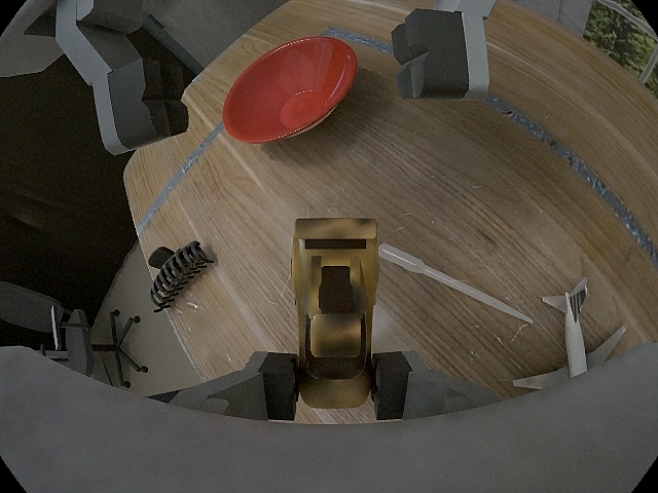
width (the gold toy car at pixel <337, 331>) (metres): 0.022
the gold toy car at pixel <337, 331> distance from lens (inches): 2.7
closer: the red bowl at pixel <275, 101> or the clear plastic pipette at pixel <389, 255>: clear plastic pipette
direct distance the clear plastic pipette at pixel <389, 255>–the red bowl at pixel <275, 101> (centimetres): 24.1
